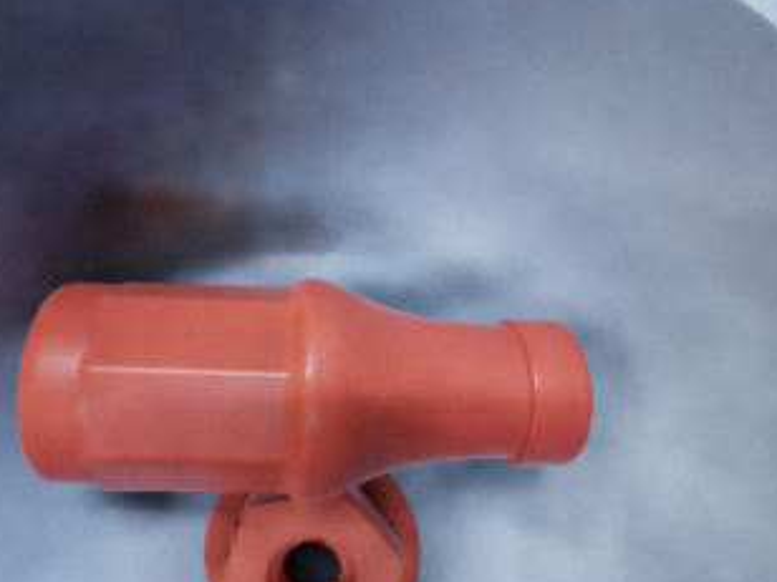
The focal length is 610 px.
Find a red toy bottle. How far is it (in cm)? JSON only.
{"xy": [303, 414], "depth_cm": 7.0}
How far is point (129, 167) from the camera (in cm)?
8.8
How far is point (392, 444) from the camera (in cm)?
7.5
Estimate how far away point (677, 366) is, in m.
0.084
